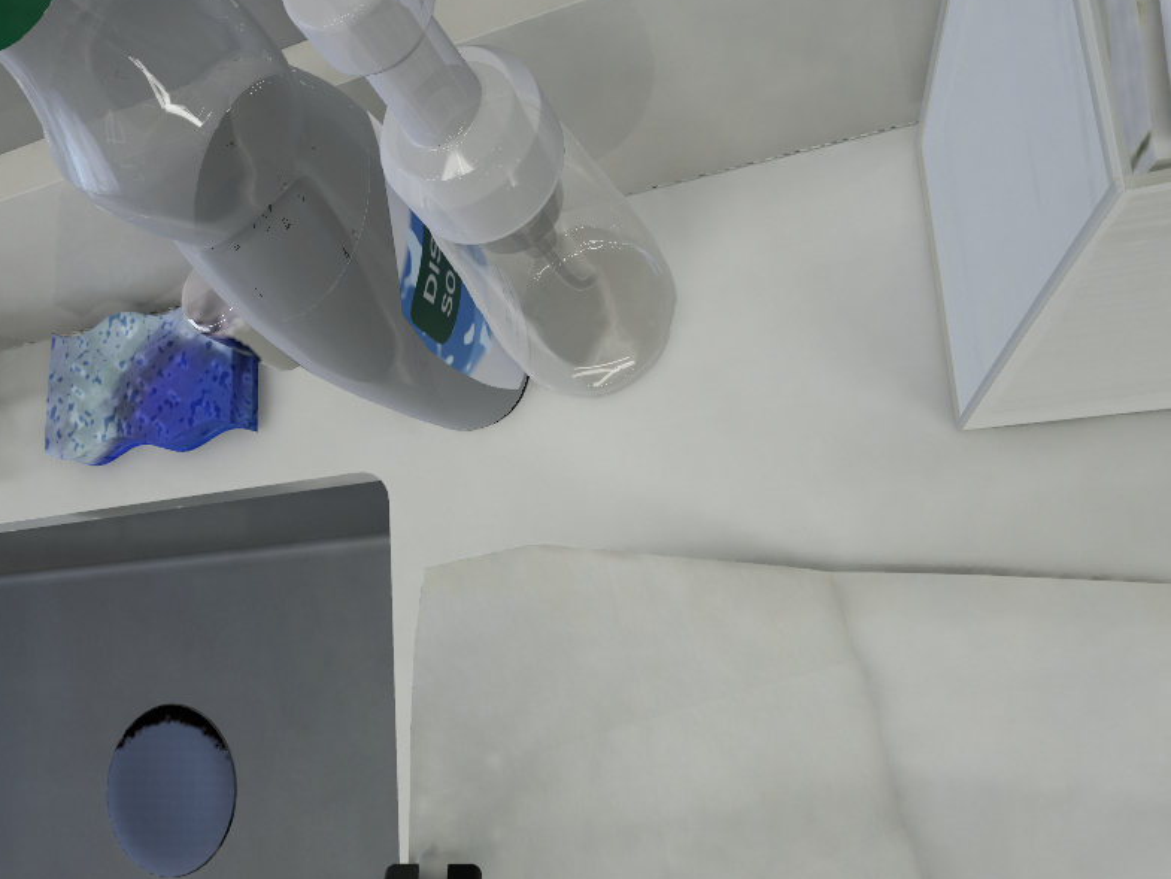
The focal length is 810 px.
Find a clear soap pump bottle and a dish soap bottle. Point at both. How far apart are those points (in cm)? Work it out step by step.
Clear soap pump bottle: at (597, 255), depth: about 22.9 cm
Dish soap bottle: at (157, 142), depth: about 15.8 cm
Difference in the image plane: about 9.5 cm
Depth difference = 22.9 - 15.8 = 7.1 cm
Straight-line distance = sqrt(difference in the image plane^2 + depth difference^2) = sqrt(9.5^2 + 7.1^2) = 11.9 cm
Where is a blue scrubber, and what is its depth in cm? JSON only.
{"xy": [184, 402], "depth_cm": 36.2}
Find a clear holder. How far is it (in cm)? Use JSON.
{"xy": [1038, 309], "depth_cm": 16.4}
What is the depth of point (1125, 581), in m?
0.24
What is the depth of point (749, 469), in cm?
28.3
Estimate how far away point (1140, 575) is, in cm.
23.6
